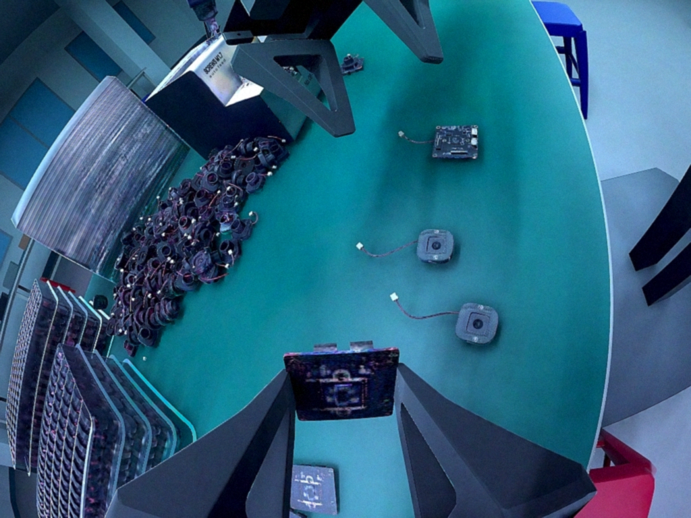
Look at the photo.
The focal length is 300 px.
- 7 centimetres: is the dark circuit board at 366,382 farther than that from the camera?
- Yep
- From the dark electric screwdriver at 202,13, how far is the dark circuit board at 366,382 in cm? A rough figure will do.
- 39 centimetres
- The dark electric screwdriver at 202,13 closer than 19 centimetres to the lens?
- Nope
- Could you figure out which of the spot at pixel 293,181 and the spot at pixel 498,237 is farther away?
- The spot at pixel 293,181
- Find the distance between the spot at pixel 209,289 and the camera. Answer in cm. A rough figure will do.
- 30 centimetres
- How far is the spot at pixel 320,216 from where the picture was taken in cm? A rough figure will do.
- 28 centimetres
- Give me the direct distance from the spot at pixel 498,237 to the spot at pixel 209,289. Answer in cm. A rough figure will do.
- 28 centimetres
